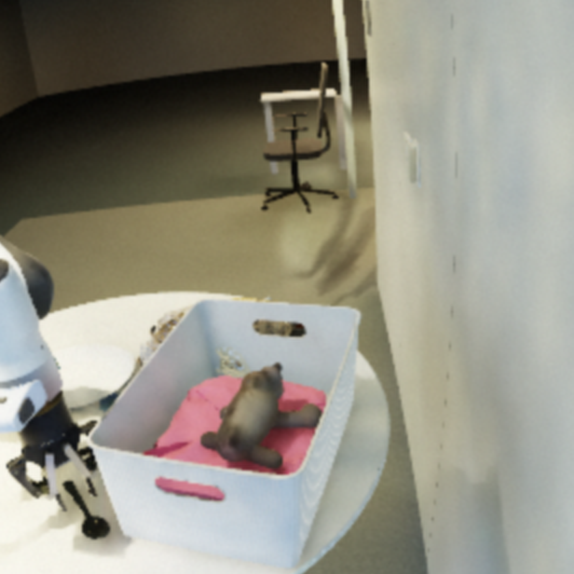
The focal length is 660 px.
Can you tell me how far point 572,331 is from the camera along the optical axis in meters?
0.790

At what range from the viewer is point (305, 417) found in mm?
837

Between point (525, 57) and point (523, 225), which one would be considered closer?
point (525, 57)

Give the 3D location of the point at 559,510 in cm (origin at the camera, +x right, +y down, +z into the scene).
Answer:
(38.1, 29.1, 81.4)

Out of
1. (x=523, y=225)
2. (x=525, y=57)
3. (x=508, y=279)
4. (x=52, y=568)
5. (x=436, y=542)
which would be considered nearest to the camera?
(x=52, y=568)

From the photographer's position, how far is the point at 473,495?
4.475 ft

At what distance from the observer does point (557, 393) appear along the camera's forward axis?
84.7 centimetres

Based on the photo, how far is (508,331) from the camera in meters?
1.102

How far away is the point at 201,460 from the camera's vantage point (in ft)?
2.669

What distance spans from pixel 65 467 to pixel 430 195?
1289 millimetres

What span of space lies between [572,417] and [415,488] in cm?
165.8

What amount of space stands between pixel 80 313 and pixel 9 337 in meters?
0.707

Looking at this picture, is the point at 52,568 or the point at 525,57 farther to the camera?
the point at 525,57

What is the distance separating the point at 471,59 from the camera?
120.2 cm

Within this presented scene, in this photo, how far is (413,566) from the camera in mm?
2002

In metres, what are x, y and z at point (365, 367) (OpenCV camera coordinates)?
(0.137, 0.137, 1.126)

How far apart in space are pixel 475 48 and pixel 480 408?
71.5 cm

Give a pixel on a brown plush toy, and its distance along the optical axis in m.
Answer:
(244, 406), 0.800 m

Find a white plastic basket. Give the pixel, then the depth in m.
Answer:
(324, 359), 1.029 m
